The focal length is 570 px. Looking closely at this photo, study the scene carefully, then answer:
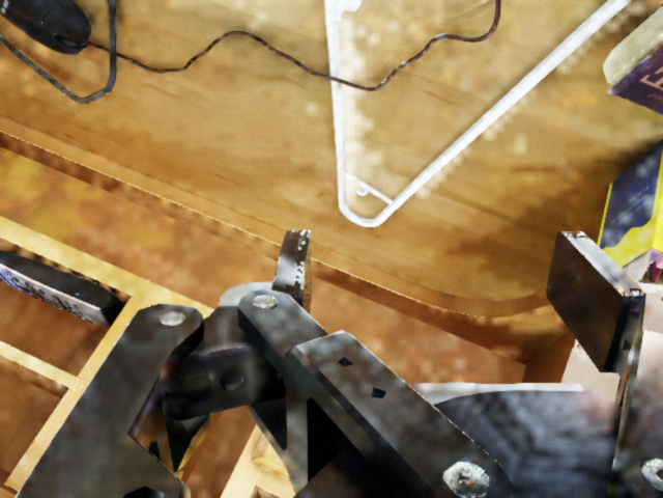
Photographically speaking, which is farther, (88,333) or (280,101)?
(88,333)

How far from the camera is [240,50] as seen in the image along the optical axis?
0.414 metres

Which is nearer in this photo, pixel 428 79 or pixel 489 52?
pixel 489 52

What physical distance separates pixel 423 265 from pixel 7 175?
1.637 feet

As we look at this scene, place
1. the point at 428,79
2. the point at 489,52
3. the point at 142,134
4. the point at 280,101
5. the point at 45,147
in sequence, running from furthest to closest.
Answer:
the point at 45,147, the point at 142,134, the point at 280,101, the point at 428,79, the point at 489,52

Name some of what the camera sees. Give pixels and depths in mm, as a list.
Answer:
- white hanger (552, 62): 312 mm

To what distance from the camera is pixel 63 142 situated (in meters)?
0.652

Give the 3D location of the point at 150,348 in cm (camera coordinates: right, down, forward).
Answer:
(-3.2, 1.8, 10.2)

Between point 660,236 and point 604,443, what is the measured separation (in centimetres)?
24.6

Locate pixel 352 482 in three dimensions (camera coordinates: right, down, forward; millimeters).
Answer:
(3, 32, 79)

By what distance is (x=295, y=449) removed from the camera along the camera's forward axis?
10.3 cm

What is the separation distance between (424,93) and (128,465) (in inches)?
13.39

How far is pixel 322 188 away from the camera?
51.8 centimetres

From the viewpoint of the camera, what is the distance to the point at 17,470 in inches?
15.54

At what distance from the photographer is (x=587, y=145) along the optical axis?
358 mm

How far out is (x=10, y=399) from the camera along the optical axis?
21.70 inches

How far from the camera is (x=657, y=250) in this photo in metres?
0.287

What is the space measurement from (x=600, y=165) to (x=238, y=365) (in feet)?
1.072
